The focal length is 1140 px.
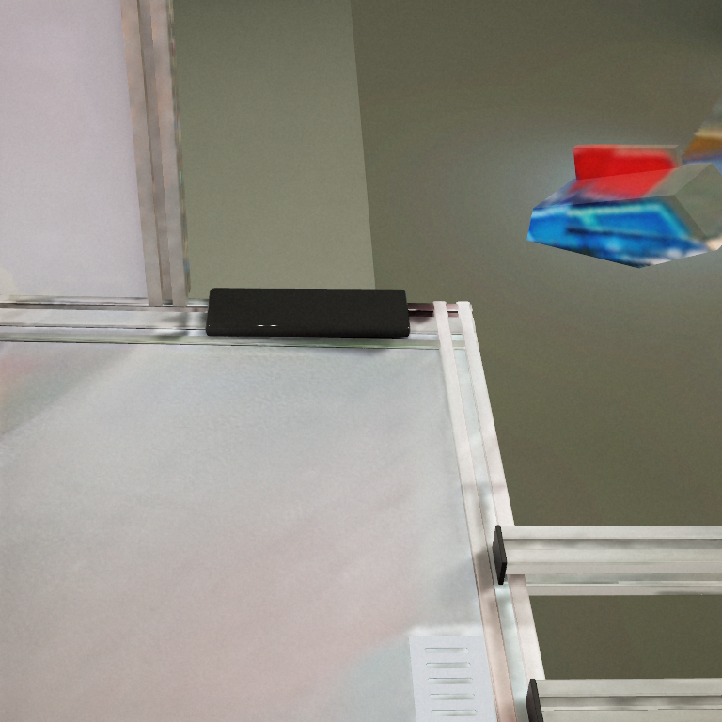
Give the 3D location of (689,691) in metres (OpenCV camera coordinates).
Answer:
(0.169, 0.170, 0.584)

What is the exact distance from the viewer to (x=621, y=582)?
666 mm

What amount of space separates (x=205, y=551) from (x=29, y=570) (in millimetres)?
101

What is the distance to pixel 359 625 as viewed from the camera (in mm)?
633

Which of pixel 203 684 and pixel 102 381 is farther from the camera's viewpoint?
pixel 102 381

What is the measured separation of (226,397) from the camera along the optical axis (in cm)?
78.9

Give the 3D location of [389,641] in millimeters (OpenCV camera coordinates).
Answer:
(16, 154, 625)

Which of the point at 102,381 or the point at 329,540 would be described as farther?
the point at 102,381

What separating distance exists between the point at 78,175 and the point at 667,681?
1.729 ft

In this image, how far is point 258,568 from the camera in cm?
66.5

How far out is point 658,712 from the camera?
0.573m

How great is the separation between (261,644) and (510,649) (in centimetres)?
13.7

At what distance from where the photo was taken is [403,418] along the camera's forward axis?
77.6 centimetres

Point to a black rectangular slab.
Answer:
(323, 306)

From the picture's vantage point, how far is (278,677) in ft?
1.982

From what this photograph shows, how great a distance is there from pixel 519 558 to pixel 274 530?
0.148 meters

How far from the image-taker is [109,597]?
644mm

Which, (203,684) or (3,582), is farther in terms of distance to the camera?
(3,582)
